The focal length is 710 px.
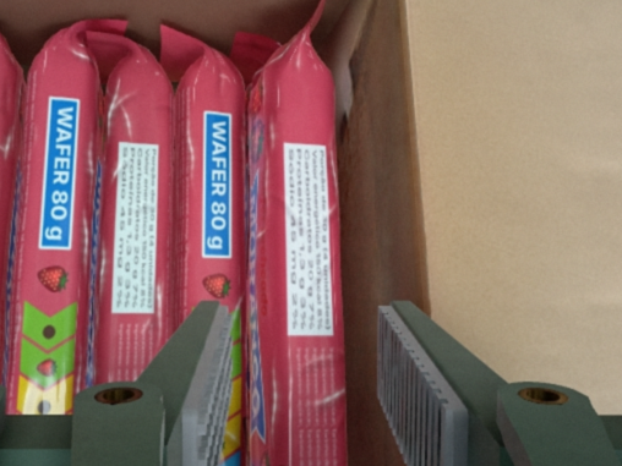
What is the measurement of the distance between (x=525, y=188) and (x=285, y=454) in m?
0.11

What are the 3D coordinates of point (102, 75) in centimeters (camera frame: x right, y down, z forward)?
(-9.2, -6.9, 30.4)

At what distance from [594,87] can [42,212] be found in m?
0.19

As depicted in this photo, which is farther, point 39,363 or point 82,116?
point 82,116

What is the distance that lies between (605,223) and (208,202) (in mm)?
139

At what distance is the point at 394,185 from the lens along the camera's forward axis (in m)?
0.22

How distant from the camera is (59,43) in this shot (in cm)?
26.8

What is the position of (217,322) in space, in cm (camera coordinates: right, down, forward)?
(-2.0, 1.9, 14.8)

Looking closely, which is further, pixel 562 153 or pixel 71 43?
pixel 71 43

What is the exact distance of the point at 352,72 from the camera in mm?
259

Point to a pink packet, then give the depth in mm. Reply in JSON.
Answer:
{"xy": [285, 411], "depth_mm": 220}

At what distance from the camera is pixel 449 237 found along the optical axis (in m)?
0.20

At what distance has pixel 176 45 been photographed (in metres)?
0.28

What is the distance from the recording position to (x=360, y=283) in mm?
244

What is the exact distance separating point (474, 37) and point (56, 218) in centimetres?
15.6

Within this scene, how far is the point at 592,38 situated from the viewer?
221 mm

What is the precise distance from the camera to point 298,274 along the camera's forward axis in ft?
0.75

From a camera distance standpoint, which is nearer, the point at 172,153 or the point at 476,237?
the point at 476,237
